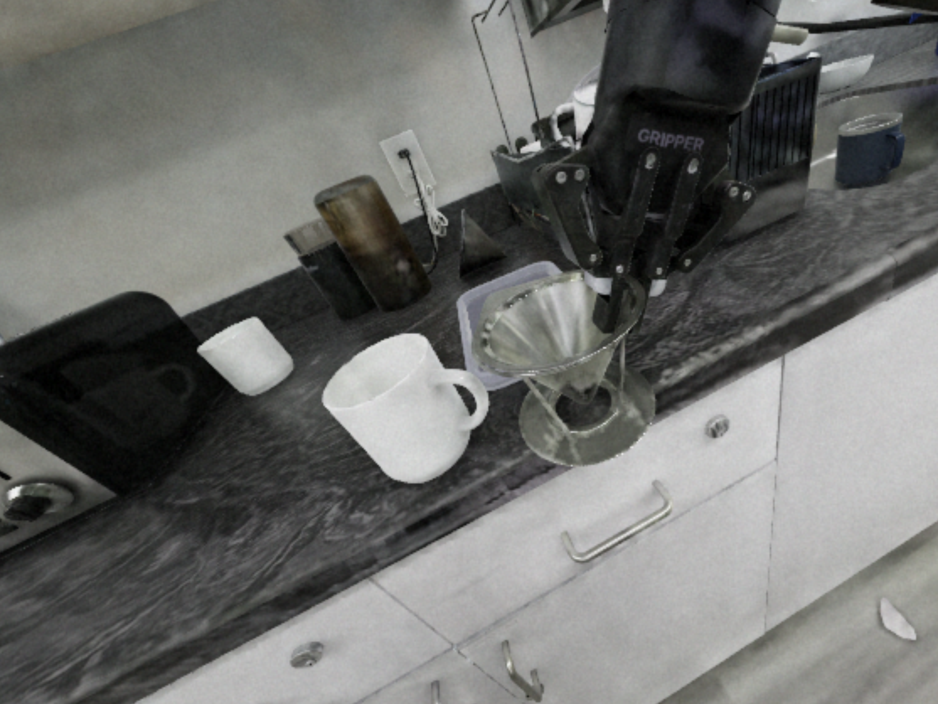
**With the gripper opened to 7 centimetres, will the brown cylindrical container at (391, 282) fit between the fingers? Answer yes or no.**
no

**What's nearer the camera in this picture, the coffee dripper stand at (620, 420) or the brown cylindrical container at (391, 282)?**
coffee dripper stand

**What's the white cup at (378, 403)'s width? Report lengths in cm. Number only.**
7.7

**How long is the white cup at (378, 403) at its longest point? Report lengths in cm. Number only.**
11.2

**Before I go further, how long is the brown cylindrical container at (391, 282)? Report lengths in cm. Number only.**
19.2

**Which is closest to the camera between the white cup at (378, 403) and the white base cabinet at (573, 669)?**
white cup

